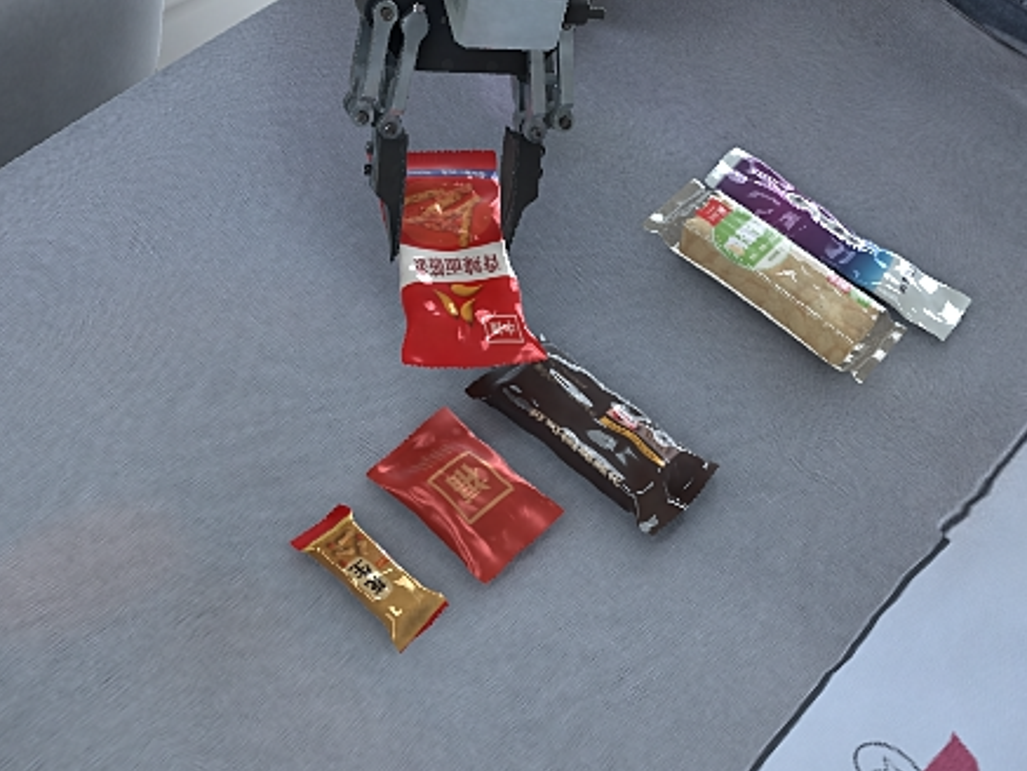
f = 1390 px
Question: The red sachet @ x=499, y=527 — how wide is it in reality?
a) 20 mm b) 49 mm c) 31 mm
Answer: b)

Question: Do you know how wide the beige snack bar @ x=790, y=287 is?
a) 23 mm b) 40 mm
Answer: b)

Question: Looking at this picture, how long is the beige snack bar @ x=790, y=287?
a) 33 mm b) 69 mm c) 144 mm d) 16 mm
Answer: c)

Question: Give the depth of the dark wrapped snack bar @ x=612, y=466 relative to the camera.
a) 2925 mm b) 312 mm c) 1387 mm d) 657 mm
Answer: d)

Question: Which one is more distant from the lens: the red sachet @ x=499, y=527 or the beige snack bar @ x=790, y=287?
a) the red sachet b) the beige snack bar
Answer: b)

Question: From where this photo was taken, how far away is the red spicy snack packet?
a) 617 mm b) 1240 mm c) 307 mm d) 2492 mm
Answer: a)

